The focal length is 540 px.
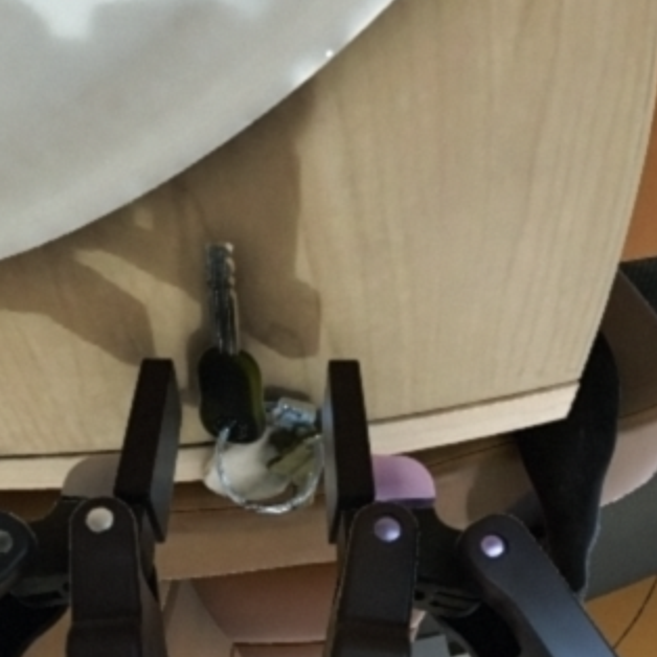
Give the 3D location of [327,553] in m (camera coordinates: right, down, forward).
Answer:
(0.002, 0.133, 0.304)

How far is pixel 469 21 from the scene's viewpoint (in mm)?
89

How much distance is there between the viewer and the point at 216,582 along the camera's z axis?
93.8cm

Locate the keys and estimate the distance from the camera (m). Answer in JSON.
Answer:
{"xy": [241, 478], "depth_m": 0.163}

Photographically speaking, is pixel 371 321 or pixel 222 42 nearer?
pixel 222 42

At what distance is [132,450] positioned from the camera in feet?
0.324

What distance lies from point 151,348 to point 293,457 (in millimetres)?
51

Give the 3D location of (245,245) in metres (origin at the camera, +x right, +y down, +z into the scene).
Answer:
(-0.018, -0.018, 0.115)

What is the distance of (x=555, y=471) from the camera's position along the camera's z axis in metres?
0.244

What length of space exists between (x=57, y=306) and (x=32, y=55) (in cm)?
6.2

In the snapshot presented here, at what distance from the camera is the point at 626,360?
0.298 meters

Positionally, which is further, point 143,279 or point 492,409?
point 492,409

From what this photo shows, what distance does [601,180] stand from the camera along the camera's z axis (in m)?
0.118

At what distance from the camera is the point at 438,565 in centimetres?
9.0

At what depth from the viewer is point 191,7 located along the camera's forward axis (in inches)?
2.94

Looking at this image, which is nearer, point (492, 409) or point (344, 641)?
point (344, 641)

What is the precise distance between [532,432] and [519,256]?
0.489 feet

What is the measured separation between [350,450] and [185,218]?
2.28 inches
